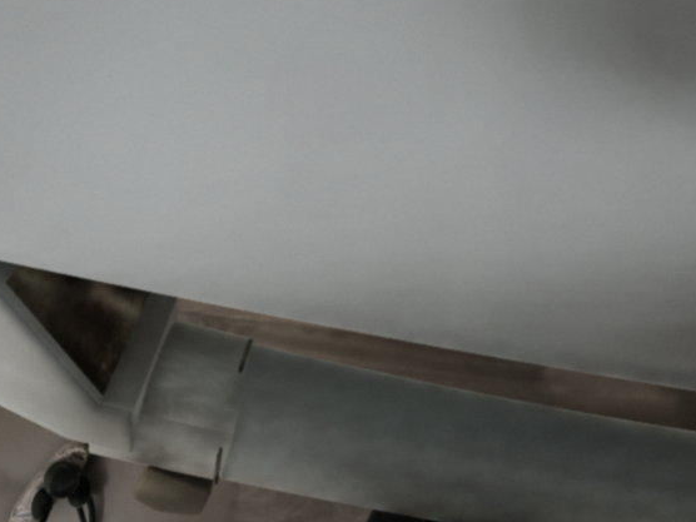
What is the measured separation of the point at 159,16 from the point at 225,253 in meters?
0.023

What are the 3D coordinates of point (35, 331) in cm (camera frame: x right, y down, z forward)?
(-4.1, 0.9, 6.7)

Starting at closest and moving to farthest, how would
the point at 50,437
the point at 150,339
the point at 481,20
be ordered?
the point at 481,20, the point at 150,339, the point at 50,437

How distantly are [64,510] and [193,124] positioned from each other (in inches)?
30.34

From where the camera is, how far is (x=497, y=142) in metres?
0.047

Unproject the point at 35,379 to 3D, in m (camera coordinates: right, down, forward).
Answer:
(-0.045, 0.017, 0.072)

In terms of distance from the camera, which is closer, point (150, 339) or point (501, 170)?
point (501, 170)

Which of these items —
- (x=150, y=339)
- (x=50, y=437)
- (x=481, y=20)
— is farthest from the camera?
(x=50, y=437)

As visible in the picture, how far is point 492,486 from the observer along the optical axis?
9.7 centimetres

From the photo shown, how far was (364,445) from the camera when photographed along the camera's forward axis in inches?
3.68

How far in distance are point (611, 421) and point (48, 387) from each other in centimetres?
11.0

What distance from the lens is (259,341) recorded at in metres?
0.692

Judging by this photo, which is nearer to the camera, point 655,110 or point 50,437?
point 655,110

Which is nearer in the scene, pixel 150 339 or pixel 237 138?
pixel 237 138

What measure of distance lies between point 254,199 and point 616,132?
32 millimetres

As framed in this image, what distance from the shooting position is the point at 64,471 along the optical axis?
0.605 m

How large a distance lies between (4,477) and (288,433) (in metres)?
0.743

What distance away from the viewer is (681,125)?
0.151ft

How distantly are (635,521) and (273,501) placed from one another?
65.0 centimetres

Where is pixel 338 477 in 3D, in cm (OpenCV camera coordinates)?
(-0.2, 3.8, 9.2)

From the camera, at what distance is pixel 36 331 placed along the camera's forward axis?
0.067 m

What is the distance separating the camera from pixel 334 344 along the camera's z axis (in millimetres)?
702

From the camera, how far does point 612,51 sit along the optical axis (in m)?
0.042
